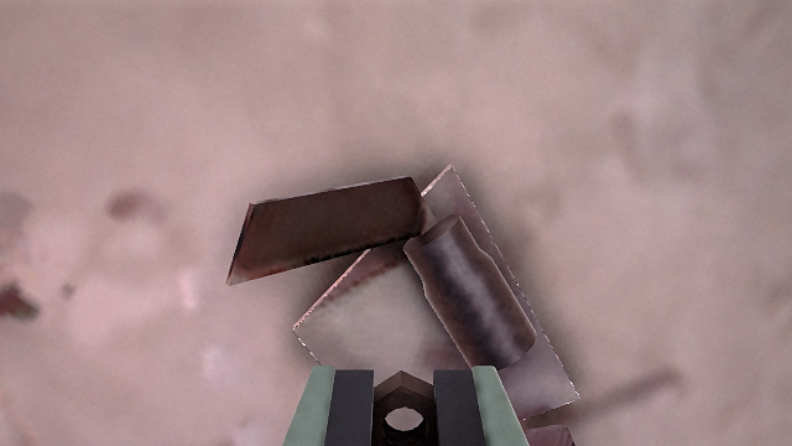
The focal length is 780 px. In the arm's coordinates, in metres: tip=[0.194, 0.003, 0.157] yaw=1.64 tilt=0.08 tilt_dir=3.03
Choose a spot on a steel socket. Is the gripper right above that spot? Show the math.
Steel socket: at (454, 288)
Going straight down, the gripper lands at: (398, 315)
Error right in the picture ≈ 0.014 m
Error up in the picture ≈ 0.014 m
Picture right, in the arm's axes = (cos(yaw), sin(yaw)) = (cos(1.64), sin(1.64)) = (-0.069, 0.998)
Picture up, in the arm's axes = (-sin(yaw), cos(yaw)) = (-0.998, -0.069)
Move = error right × picture right + error up × picture up = 0.014 × (-0.069, 0.998) + 0.014 × (-0.998, -0.069) = (-0.015, 0.013) m
New position = tip + move = (0.194, 0.003) + (-0.015, 0.013) = (0.179, 0.016) m
Distance to move = √((-0.015)² + 0.013²) = 0.01985 m
Lined up (within 0.02 m)? 0.01985 < 0.02, so yes
